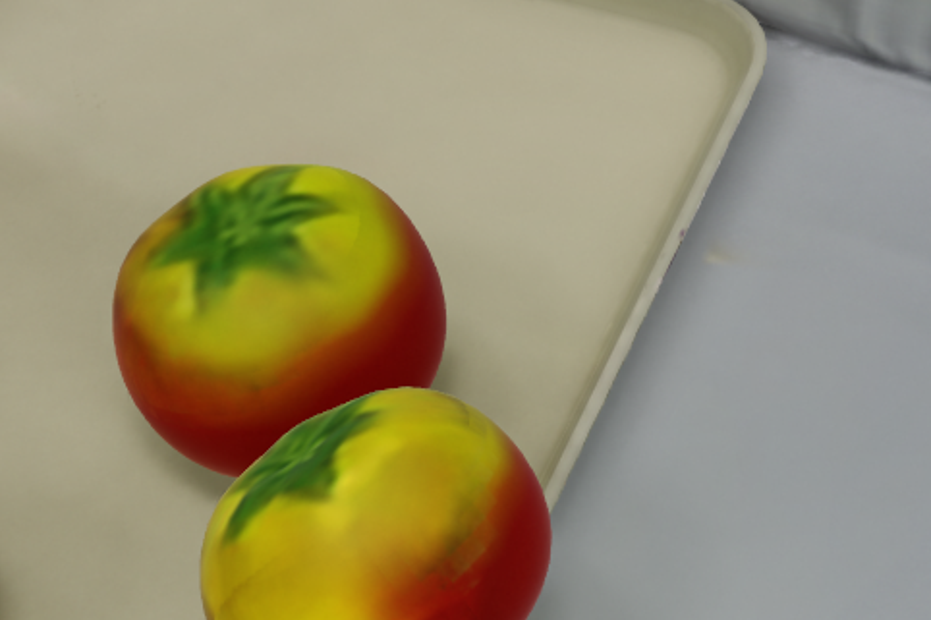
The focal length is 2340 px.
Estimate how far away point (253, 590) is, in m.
0.457
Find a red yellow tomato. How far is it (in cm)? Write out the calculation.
Location: (259, 337)
Endpoints: (122, 375), (420, 236)
Size in pixels = √((420 − 122)² + (375 − 236)²) = 329 px
Physical size ≈ 7.2 cm
Distance = focal length × physical size / size in pixels = 2340 × 7.2 / 329 = 51.2 cm
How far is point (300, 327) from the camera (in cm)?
49.3
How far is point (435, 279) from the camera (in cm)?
52.2
